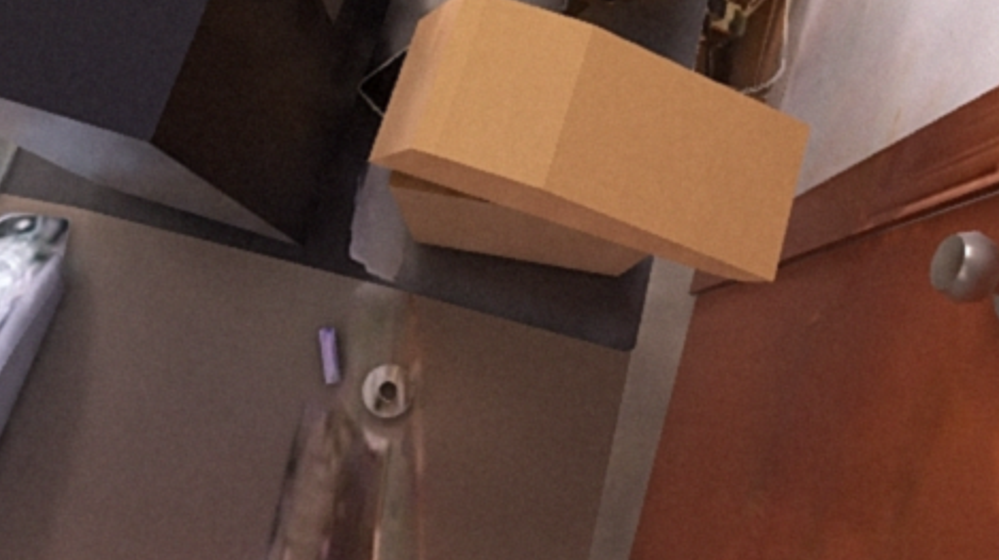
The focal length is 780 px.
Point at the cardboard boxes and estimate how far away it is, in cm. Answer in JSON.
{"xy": [567, 133], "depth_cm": 47.0}
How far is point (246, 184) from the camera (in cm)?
57.2
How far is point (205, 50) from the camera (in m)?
0.449
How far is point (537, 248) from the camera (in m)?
0.688
